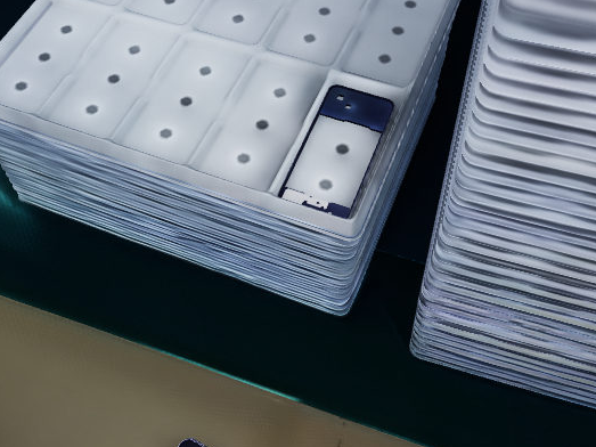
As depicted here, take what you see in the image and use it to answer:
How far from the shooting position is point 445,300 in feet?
2.112

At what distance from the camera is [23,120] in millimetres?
689

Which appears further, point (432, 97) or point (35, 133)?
point (432, 97)

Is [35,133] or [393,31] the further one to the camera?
[393,31]

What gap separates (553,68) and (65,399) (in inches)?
24.00

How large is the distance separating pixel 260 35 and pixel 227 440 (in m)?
0.461

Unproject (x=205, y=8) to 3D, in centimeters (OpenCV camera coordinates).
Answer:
(-11.1, -25.8, 77.9)

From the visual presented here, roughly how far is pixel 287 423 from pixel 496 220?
343 millimetres

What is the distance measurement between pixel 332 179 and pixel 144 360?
12.11 inches

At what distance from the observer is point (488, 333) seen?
670 millimetres

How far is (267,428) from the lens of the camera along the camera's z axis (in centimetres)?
71.4

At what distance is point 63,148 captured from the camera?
703 millimetres

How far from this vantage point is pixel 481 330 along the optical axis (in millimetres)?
666

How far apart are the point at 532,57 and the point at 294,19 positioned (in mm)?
447

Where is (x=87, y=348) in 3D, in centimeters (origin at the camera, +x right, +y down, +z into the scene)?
(-24.7, 14.6, 75.7)

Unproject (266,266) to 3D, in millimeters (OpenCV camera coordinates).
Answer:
(-37, 50, 755)

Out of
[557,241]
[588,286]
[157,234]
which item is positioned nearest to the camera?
[557,241]

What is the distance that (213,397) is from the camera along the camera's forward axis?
0.730 m

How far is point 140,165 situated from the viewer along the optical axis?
0.671 meters

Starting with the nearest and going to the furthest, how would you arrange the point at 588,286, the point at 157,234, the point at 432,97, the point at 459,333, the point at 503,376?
the point at 588,286, the point at 459,333, the point at 503,376, the point at 157,234, the point at 432,97

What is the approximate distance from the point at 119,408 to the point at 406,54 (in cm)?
51.6

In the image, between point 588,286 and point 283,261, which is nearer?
point 588,286

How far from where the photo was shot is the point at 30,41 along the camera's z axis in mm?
758
